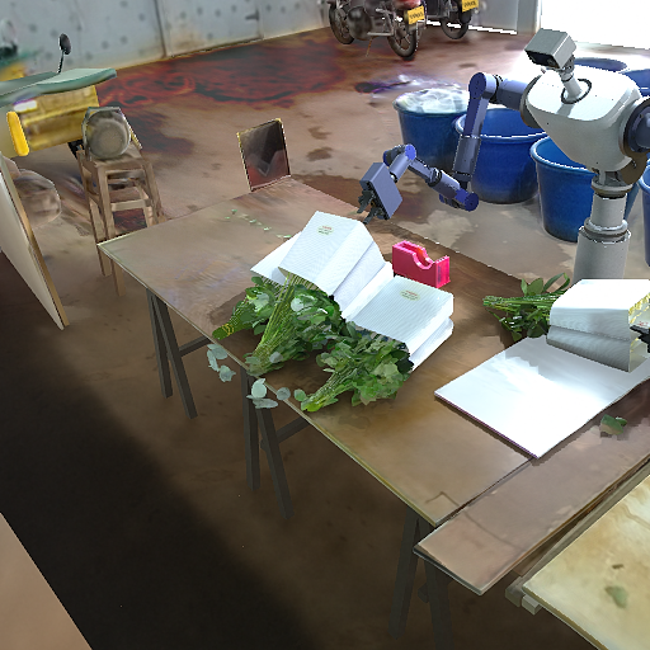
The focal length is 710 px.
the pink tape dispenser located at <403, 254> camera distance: 2.30 meters
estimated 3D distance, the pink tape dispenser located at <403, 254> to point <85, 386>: 1.69 meters
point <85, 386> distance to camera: 3.21 meters
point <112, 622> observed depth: 2.18 meters
